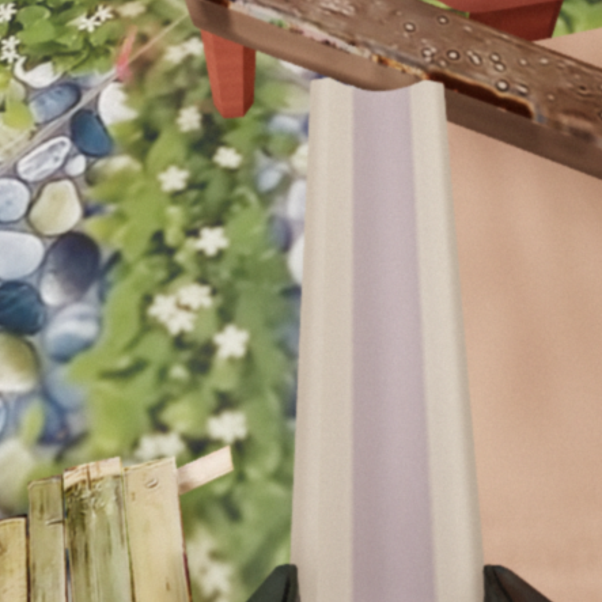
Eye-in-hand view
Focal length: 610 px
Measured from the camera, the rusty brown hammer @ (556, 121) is 21.3 centimeters away.
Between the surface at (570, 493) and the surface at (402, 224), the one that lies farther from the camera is the surface at (570, 493).
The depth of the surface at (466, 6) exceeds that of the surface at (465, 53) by 4.5 centimeters.
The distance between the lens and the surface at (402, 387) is 10.9 centimeters.
